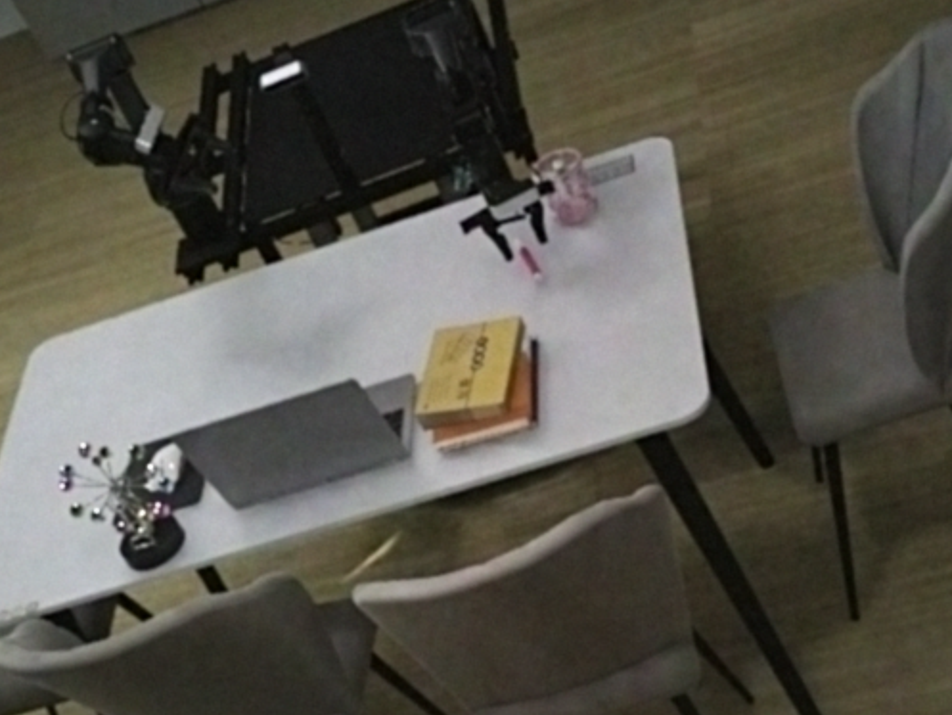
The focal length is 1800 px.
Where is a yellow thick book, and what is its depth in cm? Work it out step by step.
Pixel: (479, 386)
Edge pixels: (421, 381), (518, 365)
Apparent size = sqrt((518 - 421)^2 + (381 - 365)^2) = 98 px
Real size: about 15.0 cm
Distance from the camera = focal length * real size / apparent size = 1800 * 15.0 / 98 = 275.5 cm
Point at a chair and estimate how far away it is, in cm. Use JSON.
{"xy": [590, 593], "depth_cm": 238.8}
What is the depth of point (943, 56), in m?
2.785
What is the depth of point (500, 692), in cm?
263.3
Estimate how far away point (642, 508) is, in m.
2.362
